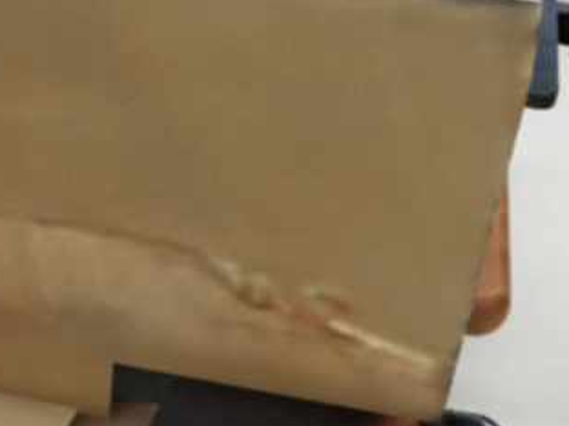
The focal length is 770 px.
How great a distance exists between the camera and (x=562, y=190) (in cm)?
190.1

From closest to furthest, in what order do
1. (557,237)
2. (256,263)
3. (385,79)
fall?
(385,79) < (256,263) < (557,237)

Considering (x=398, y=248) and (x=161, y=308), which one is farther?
(x=161, y=308)

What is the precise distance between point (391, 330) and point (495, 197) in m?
0.09

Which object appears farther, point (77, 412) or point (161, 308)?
point (77, 412)

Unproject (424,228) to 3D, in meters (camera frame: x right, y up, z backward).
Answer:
(0.054, -0.006, -0.297)

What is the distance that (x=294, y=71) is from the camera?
26.1 centimetres

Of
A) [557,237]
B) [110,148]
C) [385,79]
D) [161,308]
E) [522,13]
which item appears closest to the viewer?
[522,13]

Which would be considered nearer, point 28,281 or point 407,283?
point 407,283

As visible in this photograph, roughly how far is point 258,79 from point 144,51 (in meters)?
0.04

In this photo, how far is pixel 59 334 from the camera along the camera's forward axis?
40.5 centimetres

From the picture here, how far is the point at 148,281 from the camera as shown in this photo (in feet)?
1.18

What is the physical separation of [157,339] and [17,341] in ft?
0.27

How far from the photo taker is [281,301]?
13.66 inches

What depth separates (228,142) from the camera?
290 millimetres

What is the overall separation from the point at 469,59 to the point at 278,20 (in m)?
0.06

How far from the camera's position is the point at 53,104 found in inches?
11.74

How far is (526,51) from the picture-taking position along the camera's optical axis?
0.23 m

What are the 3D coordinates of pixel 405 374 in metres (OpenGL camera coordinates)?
(0.057, -0.077, -0.363)

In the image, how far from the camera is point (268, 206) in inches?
12.14

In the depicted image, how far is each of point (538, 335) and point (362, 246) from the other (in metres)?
1.24

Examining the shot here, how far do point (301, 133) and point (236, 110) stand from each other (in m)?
0.03

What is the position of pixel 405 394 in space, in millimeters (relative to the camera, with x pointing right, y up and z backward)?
(59, -89, -374)
